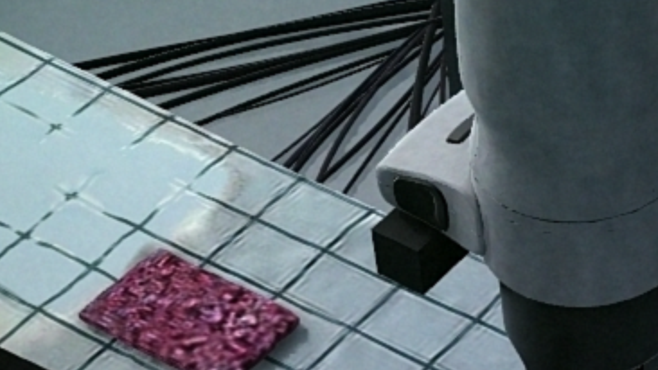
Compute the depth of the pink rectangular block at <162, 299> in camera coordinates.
4.4ft
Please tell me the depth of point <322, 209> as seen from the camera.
4.5ft
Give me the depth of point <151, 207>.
4.6ft
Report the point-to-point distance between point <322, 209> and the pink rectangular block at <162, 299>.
0.3ft
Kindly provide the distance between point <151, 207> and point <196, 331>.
0.4ft
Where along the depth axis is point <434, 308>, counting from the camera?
4.3ft
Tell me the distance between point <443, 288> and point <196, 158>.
0.6ft
